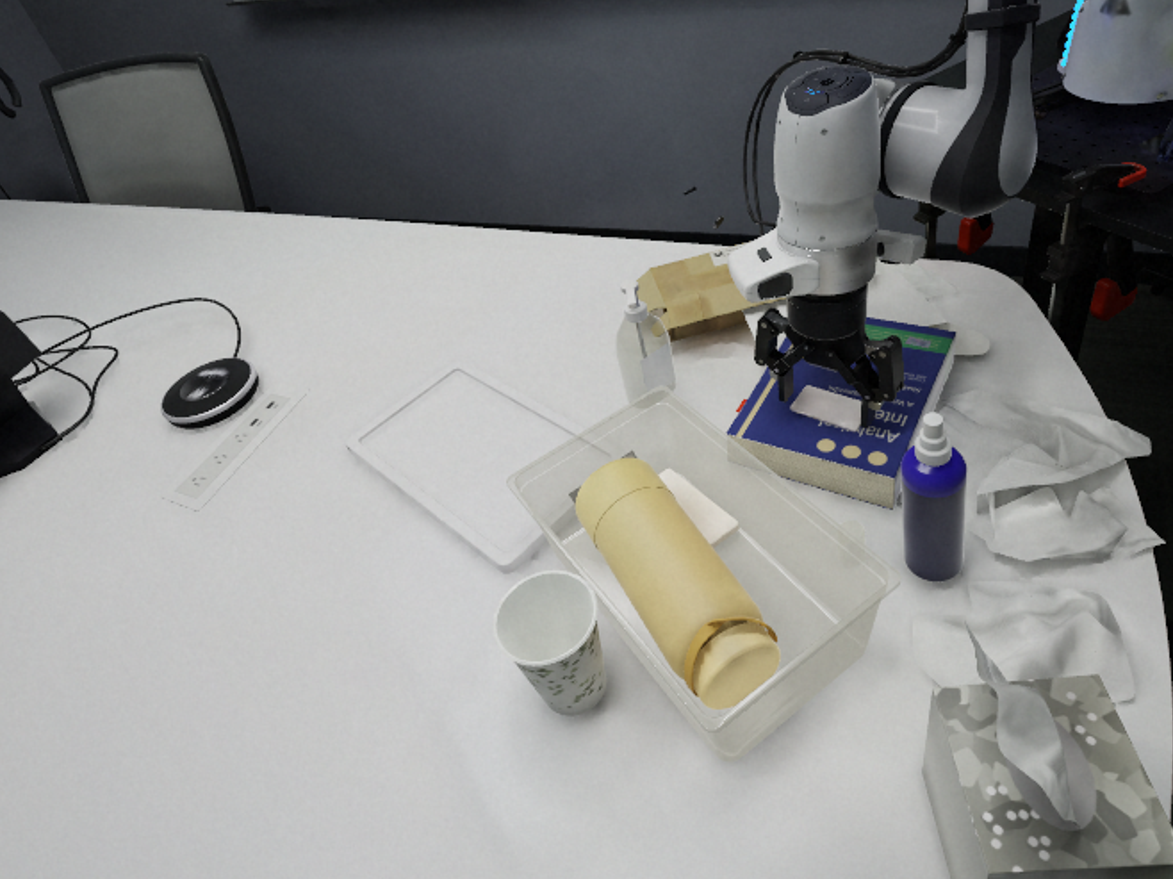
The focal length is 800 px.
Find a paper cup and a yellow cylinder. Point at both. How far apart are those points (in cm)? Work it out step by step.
Paper cup: at (564, 665), depth ~ 63.0 cm
Yellow cylinder: at (640, 503), depth ~ 74.4 cm
Gap across the image ~ 12.5 cm
Depth gap = 74.4 - 63.0 = 11.4 cm
Straight-line distance = sqrt(gap across the image**2 + depth gap**2) = sqrt(12.5**2 + 11.4**2) = 16.9 cm
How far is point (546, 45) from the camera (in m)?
2.250
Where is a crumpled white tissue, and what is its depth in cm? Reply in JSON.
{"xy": [1036, 443], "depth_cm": 81.9}
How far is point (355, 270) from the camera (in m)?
1.387
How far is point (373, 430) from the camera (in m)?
1.026
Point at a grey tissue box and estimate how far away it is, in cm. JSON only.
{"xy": [1047, 815], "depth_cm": 46.2}
